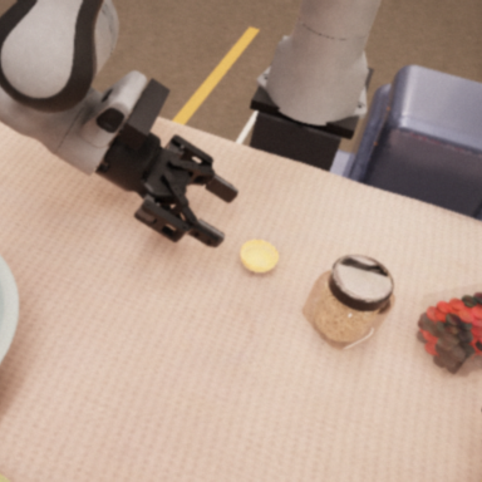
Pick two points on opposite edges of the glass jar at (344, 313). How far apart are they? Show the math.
Actual size ~ 8.8 cm
Opposite edges: (306, 298), (380, 327)
Size in the image = sqrt((380 - 306)**2 + (327 - 298)**2) = 79 px
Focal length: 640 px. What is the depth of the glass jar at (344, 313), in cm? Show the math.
Depth = focal length * actual size / size in the image = 640 * 8.8 / 79 = 71.3 cm
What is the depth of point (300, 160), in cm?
106.7
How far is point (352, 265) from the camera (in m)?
0.705
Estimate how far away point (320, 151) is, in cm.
104.2
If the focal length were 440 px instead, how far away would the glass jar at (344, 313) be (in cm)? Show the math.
Depth = focal length * actual size / size in the image = 440 * 8.8 / 79 = 49.0 cm
